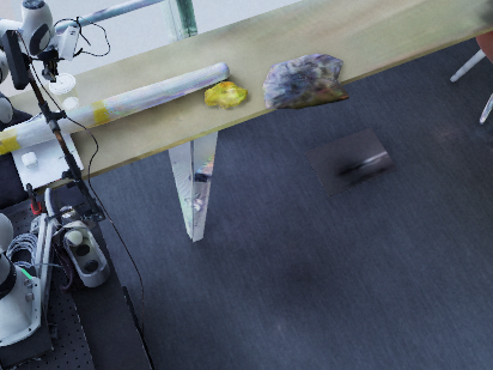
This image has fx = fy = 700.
Q1. Estimate, in the real 3D scene, the distance from the grey cable coil at [32, 260] to the clear plastic container at [71, 79]. Round it.
A1. About 2ft

Q2. The grey plastic bag at [322, 82]: how wide? Round it.
A2. About 1ft

Q3. What's the distance from my viewpoint to the grey cable coil at [32, 260]? Round it.
A3. About 7ft

Q4. Give me the range from the camera to the long wrapped package at [113, 110]. Round it.
A4. About 8ft

Q5. What's the depth of the clear plastic container at [71, 79] in this frame? Round it.
A5. About 8ft

